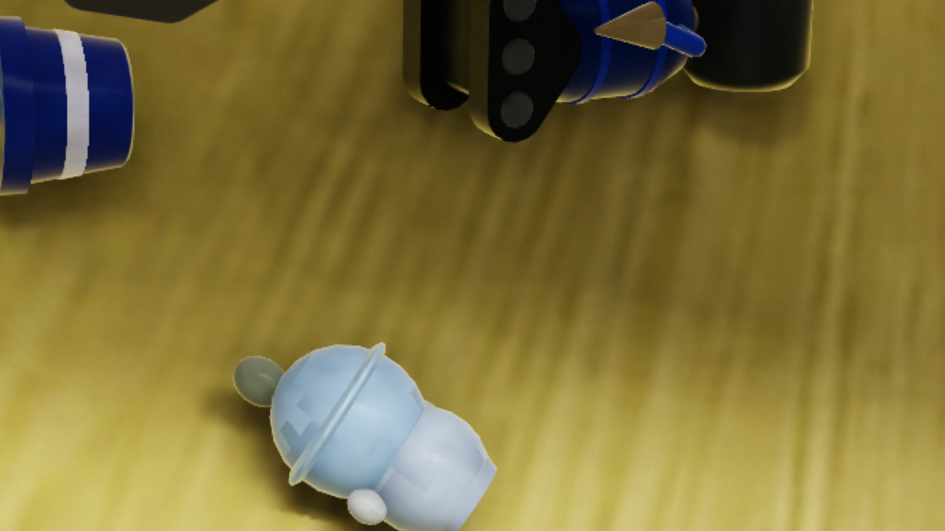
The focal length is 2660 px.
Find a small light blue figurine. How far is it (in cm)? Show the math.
Position in the image: (371, 413)
Endpoints: (289, 368), (458, 529)
Apparent size = sqrt((458 - 289)^2 + (529 - 368)^2) = 233 px
True size: about 3.1 cm
Distance from the camera = focal length * true size / apparent size = 2660 * 3.1 / 233 = 35.4 cm
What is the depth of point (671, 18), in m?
0.389
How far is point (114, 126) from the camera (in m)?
0.367
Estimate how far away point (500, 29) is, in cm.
37.3
